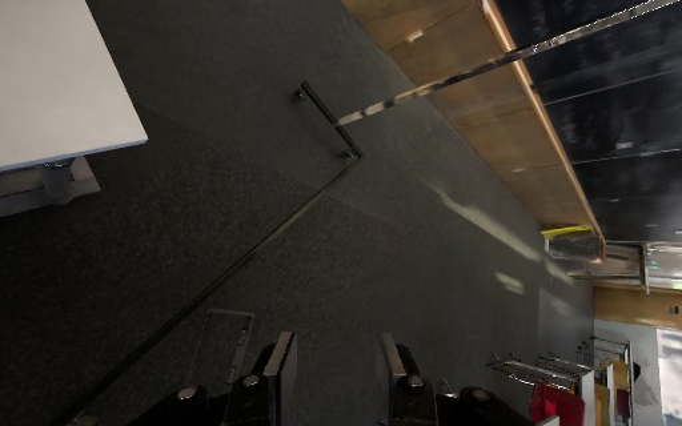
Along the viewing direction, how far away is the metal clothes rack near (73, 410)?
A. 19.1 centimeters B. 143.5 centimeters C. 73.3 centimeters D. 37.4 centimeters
C. 73.3 centimeters
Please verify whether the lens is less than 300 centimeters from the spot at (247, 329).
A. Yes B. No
A. Yes
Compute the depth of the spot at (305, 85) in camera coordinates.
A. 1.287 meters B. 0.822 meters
A. 1.287 meters
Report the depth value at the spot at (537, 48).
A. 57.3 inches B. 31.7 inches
B. 31.7 inches
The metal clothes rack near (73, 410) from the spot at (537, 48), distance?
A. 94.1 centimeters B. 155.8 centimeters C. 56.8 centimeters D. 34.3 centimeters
B. 155.8 centimeters
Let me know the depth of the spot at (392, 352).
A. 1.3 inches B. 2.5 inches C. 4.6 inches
C. 4.6 inches
